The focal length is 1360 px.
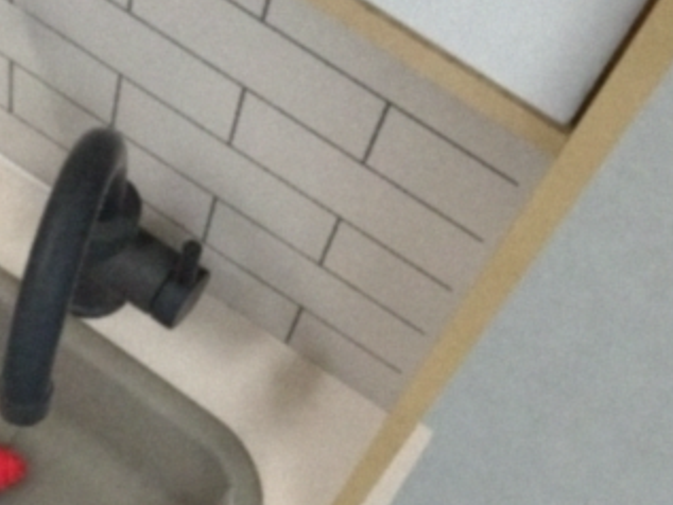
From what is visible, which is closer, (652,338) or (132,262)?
(132,262)

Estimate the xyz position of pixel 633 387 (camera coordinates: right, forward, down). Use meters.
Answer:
(0.301, 1.371, 0.137)

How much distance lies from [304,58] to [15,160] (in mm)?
211

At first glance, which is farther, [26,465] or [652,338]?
[652,338]

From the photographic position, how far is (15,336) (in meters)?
0.44

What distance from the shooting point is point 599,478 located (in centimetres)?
131.4

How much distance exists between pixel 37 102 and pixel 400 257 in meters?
0.17

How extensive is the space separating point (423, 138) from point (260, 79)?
0.06 meters

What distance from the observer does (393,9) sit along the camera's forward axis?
0.31m

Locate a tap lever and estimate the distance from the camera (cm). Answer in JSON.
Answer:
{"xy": [168, 304], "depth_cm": 54.0}

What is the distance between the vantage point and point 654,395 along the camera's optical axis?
1.37 m

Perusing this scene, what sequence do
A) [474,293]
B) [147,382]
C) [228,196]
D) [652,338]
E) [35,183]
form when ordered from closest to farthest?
[474,293] → [228,196] → [147,382] → [35,183] → [652,338]

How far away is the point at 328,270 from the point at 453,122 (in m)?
0.12

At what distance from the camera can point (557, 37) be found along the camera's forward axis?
287mm

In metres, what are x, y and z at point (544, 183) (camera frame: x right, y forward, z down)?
(0.047, 0.303, -0.015)

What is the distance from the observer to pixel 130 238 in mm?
539

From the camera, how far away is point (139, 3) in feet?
1.55

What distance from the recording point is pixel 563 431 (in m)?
1.33
